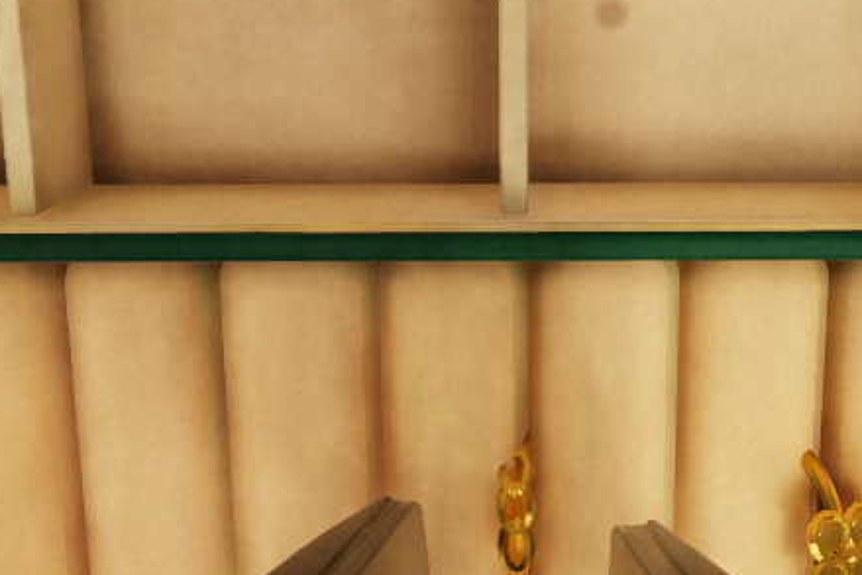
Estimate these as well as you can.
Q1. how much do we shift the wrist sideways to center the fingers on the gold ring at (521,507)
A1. 0.1 cm right.

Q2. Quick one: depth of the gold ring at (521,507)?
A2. 12.2 cm.

